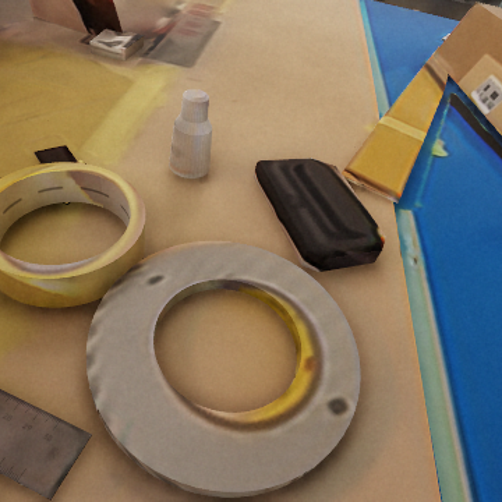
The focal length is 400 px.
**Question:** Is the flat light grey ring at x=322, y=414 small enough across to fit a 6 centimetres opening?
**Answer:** No

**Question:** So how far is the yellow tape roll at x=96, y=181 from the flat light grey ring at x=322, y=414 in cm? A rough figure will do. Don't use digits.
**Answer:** Eighteen centimetres

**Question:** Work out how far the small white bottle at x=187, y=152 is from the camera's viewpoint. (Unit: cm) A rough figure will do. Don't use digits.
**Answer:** Twenty-eight centimetres

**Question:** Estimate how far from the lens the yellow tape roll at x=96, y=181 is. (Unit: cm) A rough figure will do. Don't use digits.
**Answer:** Twenty-five centimetres

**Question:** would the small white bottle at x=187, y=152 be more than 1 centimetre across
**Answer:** Yes

